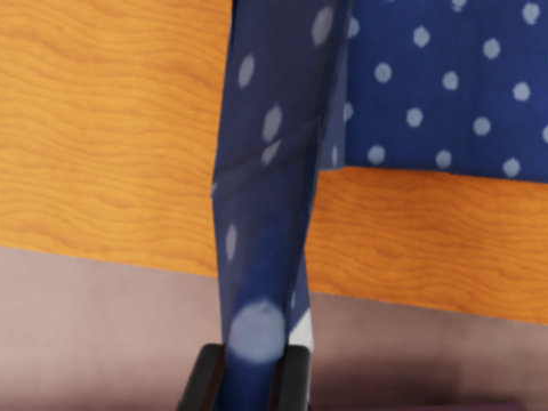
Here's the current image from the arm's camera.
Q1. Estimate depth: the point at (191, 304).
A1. The range from the camera to the point at (191, 304) is 45.6 cm.

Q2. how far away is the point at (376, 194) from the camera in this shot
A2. The z-distance from the camera to the point at (376, 194) is 39.4 cm.

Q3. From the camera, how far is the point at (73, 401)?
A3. The distance between the lens and the point at (73, 401) is 44.9 cm.

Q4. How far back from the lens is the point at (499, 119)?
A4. Measured from the camera, the point at (499, 119) is 39.7 cm away.

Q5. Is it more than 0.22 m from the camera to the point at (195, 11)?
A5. Yes.

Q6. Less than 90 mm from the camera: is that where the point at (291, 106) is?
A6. No.

